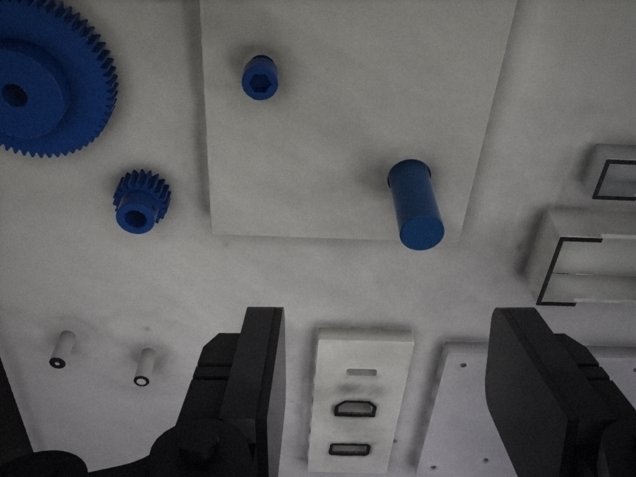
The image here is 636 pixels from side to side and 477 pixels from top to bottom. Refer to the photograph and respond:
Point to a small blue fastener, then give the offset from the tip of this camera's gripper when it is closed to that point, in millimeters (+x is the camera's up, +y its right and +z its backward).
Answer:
(256,86), offset (75, -34, -100)

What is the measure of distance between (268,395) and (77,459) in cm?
2.7

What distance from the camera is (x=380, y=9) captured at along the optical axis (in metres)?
0.21

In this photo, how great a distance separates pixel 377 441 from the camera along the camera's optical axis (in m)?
0.37

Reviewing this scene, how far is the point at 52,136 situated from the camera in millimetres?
246

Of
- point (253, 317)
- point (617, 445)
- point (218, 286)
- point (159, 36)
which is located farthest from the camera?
point (218, 286)

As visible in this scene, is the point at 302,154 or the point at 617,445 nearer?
the point at 617,445

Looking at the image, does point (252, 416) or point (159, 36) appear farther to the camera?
point (159, 36)

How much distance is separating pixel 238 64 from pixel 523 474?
0.17 meters

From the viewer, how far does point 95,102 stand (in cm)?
23.7

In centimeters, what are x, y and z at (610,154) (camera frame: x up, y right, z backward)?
(3.3, 11.5, -25.6)

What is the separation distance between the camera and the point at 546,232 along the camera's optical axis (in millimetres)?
280

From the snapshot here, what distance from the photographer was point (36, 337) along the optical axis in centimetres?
32.6

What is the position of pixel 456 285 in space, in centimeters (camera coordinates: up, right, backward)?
(-2.2, 6.5, -30.9)

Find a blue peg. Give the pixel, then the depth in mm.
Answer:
[415, 234], 227 mm

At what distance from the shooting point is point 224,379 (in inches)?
4.16

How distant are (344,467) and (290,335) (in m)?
0.11

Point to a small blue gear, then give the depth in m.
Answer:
(147,206), 0.255 m

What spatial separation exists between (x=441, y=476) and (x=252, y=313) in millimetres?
315

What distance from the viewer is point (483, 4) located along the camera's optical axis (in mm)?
214
